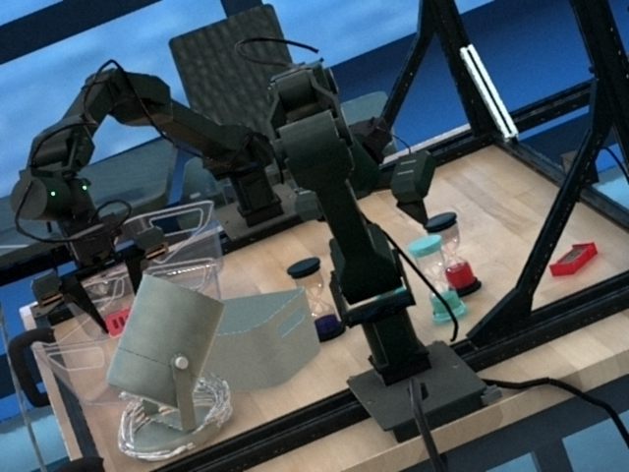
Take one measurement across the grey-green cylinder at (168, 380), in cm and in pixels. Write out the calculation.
Real size ≈ 21.5 cm
Endpoints: (162, 279), (173, 458)
Size in pixels = √((173 - 162)² + (458 - 279)²) = 179 px
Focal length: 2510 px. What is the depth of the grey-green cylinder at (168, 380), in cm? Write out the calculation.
Depth = focal length · real size / size in pixels = 2510 · 21.5 / 179 = 301.5 cm
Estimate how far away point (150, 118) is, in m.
3.508
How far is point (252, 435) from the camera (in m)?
2.938
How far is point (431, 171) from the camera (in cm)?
301.5
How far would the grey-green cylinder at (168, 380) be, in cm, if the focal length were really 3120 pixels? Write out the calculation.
Depth = focal length · real size / size in pixels = 3120 · 21.5 / 179 = 374.7 cm
